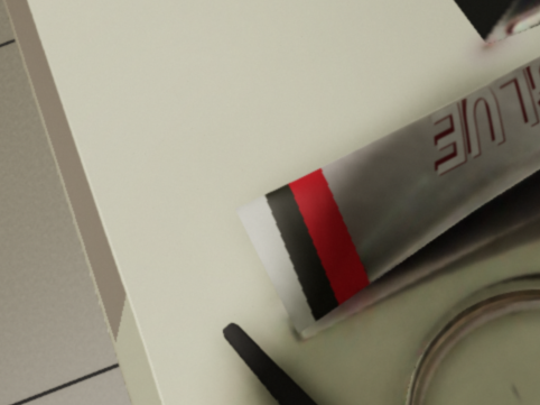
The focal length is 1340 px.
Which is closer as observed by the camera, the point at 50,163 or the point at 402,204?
the point at 402,204

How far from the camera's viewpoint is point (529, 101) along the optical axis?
17.11 inches

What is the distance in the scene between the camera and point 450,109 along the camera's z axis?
449 millimetres

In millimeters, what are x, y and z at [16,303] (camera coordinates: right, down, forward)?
(-245, 97, 1306)

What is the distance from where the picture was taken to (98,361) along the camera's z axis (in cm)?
126.4

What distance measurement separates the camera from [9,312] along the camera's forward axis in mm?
1303

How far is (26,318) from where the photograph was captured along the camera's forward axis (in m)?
1.297

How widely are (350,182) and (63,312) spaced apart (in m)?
0.879

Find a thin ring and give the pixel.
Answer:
(444,334)

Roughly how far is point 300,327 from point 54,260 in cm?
90.7

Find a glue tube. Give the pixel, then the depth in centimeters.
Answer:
[318, 237], 45.0 centimeters

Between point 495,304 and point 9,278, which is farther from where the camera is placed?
point 9,278

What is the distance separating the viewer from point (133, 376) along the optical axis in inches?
18.31

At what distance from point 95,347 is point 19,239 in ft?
0.479

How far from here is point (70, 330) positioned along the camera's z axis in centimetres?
128.4

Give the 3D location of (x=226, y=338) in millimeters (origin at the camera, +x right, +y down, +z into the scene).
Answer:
(-14, 45, 443)

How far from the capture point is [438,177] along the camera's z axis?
1.439ft

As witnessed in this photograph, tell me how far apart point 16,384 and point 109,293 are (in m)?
0.817

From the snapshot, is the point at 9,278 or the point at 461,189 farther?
the point at 9,278
